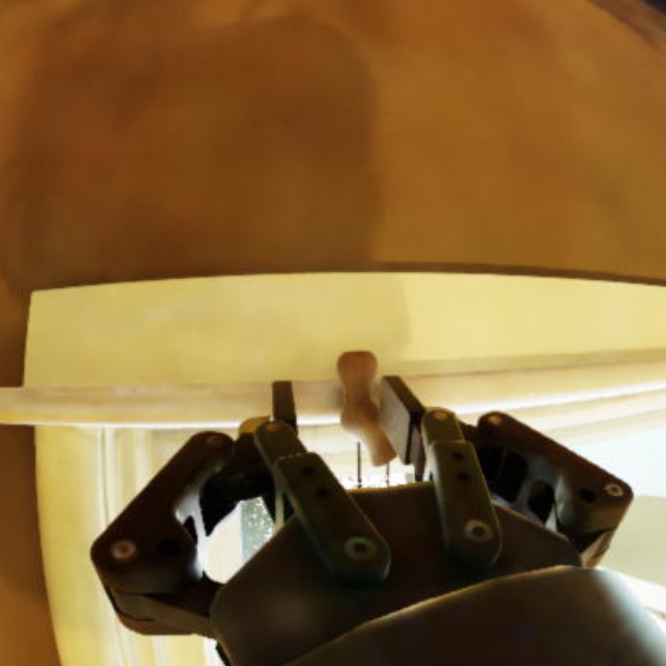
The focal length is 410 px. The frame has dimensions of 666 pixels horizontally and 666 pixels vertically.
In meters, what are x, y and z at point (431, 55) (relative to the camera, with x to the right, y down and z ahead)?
(0.101, -0.259, 0.318)

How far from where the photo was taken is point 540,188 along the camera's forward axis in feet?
0.959

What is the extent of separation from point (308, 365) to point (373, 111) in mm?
209

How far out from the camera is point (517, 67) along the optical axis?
336mm

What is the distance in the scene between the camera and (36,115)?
0.823ft

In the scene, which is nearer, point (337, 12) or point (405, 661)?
point (405, 661)

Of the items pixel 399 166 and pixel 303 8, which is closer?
pixel 399 166

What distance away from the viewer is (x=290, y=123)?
272 millimetres

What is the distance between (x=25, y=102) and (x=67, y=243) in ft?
0.598

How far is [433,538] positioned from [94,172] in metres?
0.299

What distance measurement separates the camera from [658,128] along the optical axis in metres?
0.366

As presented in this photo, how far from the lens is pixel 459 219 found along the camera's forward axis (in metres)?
0.271

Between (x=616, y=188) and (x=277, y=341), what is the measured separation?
0.351 meters

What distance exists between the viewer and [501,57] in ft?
1.103

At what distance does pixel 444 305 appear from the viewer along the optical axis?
0.756 ft

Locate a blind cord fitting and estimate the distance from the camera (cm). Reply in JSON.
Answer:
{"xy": [352, 381], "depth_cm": 17.6}

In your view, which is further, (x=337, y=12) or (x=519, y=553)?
(x=337, y=12)

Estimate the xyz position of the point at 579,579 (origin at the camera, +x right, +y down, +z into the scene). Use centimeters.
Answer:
(3.3, 3.0, 3.9)
